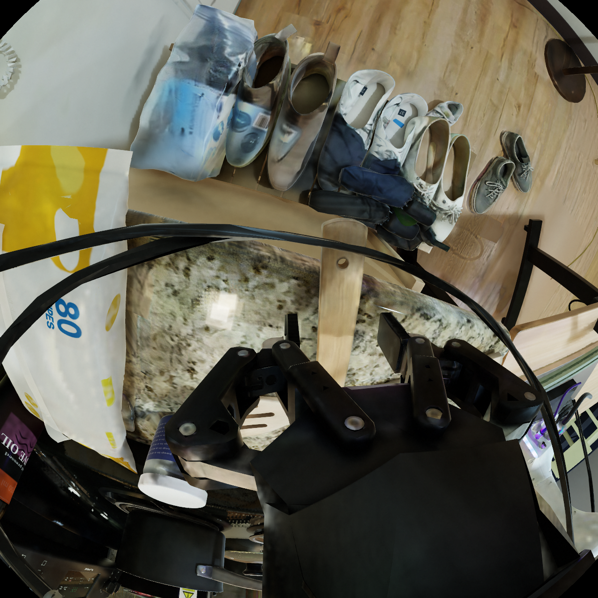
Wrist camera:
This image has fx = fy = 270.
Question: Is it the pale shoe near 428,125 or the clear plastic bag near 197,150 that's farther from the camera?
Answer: pale shoe

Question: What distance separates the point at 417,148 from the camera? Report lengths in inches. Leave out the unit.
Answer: 16.5

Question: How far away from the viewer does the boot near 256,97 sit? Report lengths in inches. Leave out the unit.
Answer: 12.3

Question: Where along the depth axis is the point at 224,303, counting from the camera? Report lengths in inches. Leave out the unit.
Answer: 6.9

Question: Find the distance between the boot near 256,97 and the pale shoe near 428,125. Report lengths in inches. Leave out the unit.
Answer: 12.4

